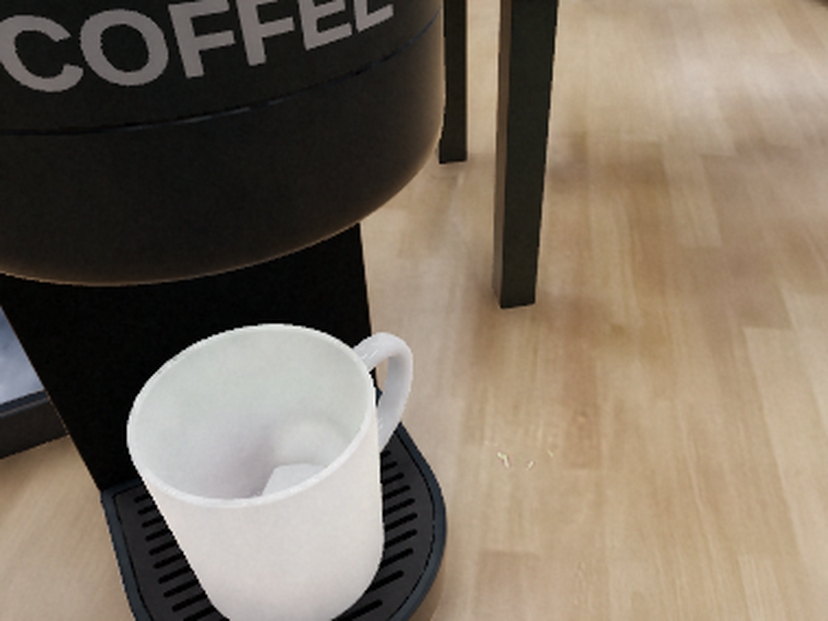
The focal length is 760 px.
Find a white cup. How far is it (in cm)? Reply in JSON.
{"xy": [232, 429], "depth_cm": 27.6}
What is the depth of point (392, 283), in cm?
44.6
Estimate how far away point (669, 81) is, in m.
0.643
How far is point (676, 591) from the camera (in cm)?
30.5
